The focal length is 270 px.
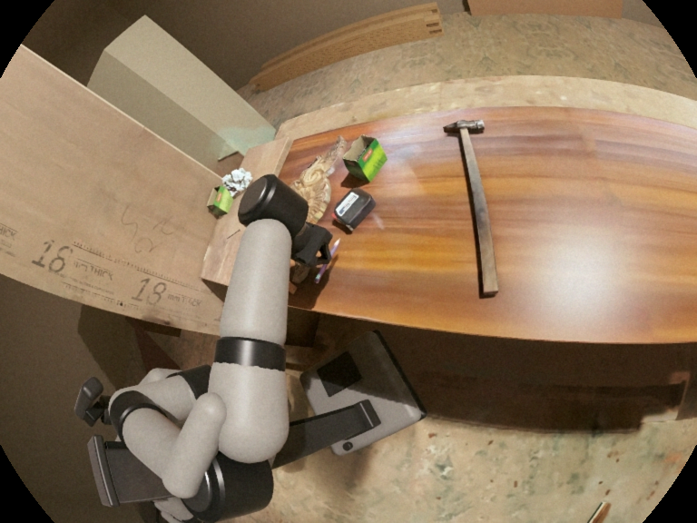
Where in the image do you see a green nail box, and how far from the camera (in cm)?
(375,154), 57.7 cm

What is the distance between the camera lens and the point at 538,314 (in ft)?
1.149

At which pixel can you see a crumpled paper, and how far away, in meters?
[238, 184], 0.883 meters

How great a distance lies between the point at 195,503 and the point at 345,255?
0.495m

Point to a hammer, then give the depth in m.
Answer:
[485, 241], 0.417 m

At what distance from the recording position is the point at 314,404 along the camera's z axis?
3.872 feet

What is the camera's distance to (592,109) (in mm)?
390

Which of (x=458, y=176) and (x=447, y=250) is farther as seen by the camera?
(x=458, y=176)

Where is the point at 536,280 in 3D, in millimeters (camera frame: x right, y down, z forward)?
(309, 30, 370)

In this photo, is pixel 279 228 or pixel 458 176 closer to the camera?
pixel 279 228

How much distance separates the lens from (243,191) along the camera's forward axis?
0.902 m

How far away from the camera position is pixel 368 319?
1.602 feet

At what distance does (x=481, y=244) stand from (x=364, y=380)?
899 millimetres

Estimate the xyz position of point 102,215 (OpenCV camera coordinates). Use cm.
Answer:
(-72.1, -13.4, 55.3)

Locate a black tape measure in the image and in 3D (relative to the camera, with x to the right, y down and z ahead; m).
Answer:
(361,205), at (0.027, -0.116, 0.556)

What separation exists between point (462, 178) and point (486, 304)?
26.0cm

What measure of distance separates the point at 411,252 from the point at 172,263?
2.525 ft

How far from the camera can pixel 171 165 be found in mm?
736

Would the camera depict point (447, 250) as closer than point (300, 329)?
Yes

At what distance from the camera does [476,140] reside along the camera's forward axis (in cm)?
51.7

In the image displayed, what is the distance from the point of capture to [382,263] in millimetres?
517
